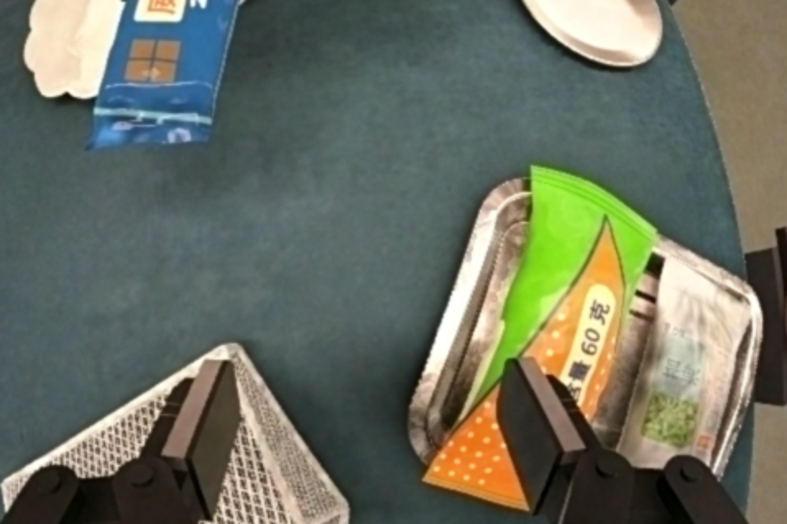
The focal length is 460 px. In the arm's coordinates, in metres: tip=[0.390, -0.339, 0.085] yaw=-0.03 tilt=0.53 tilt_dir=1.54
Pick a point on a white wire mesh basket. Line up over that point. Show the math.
White wire mesh basket: pixel (339, 506)
Going straight down, the gripper lands at: (359, 348)
Error right in the image ≈ -0.011 m
Error up in the image ≈ -0.098 m
Image right, in the arm's axes = (cos(yaw), sin(yaw)) = (cos(-0.03), sin(-0.03)) = (1.000, -0.030)
Image up, in the arm's axes = (-sin(yaw), cos(yaw)) = (0.030, 1.000)
Move = error right × image right + error up × image up = -0.011 × (1.000, -0.030) + (-0.098) × (0.030, 1.000) = (-0.014, -0.098) m
Goal = tip + move = (0.390, -0.339) + (-0.014, -0.098) = (0.376, -0.437) m
Distance to move = √((-0.014)² + (-0.098)²) = 0.099 m
Lined up before moving (within 0.02 m)? 0.099 ≥ 0.02, so no
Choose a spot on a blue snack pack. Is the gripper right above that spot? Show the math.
Blue snack pack: pixel (165, 45)
Going straight down, the gripper lands at: (359, 348)
Error right in the image ≈ -0.080 m
Error up in the image ≈ 0.125 m
Image right, in the arm's axes = (cos(yaw), sin(yaw)) = (cos(-0.03), sin(-0.03)) = (1.000, -0.030)
Image up, in the arm's axes = (-sin(yaw), cos(yaw)) = (0.030, 1.000)
Move = error right × image right + error up × image up = -0.080 × (1.000, -0.030) + 0.125 × (0.030, 1.000) = (-0.076, 0.127) m
Goal = tip + move = (0.390, -0.339) + (-0.076, 0.127) = (0.314, -0.212) m
Distance to move = √((-0.076)² + 0.127²) = 0.148 m
Lined up (within 0.02 m)? 0.148 ≥ 0.02, so no
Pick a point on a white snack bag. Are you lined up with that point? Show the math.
White snack bag: pixel (685, 391)
Going straight down, the gripper lands at: (359, 348)
Error right in the image ≈ 0.200 m
Error up in the image ≈ -0.035 m
Image right, in the arm's axes = (cos(yaw), sin(yaw)) = (cos(-0.03), sin(-0.03)) = (1.000, -0.030)
Image up, in the arm's axes = (-sin(yaw), cos(yaw)) = (0.030, 1.000)
Move = error right × image right + error up × image up = 0.200 × (1.000, -0.030) + (-0.035) × (0.030, 1.000) = (0.199, -0.041) m
Goal = tip + move = (0.390, -0.339) + (0.199, -0.041) = (0.589, -0.380) m
Distance to move = √(0.199² + (-0.041)²) = 0.203 m
Lined up (within 0.02 m)? 0.203 ≥ 0.02, so no
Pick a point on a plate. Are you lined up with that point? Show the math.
Plate: pixel (585, 5)
Going straight down, the gripper lands at: (359, 348)
Error right in the image ≈ 0.184 m
Error up in the image ≈ 0.257 m
Image right, in the arm's axes = (cos(yaw), sin(yaw)) = (cos(-0.03), sin(-0.03)) = (1.000, -0.030)
Image up, in the arm's axes = (-sin(yaw), cos(yaw)) = (0.030, 1.000)
Move = error right × image right + error up × image up = 0.184 × (1.000, -0.030) + 0.257 × (0.030, 1.000) = (0.192, 0.251) m
Goal = tip + move = (0.390, -0.339) + (0.192, 0.251) = (0.582, -0.088) m
Distance to move = √(0.192² + 0.251²) = 0.316 m
Lined up (within 0.02 m)? 0.316 ≥ 0.02, so no
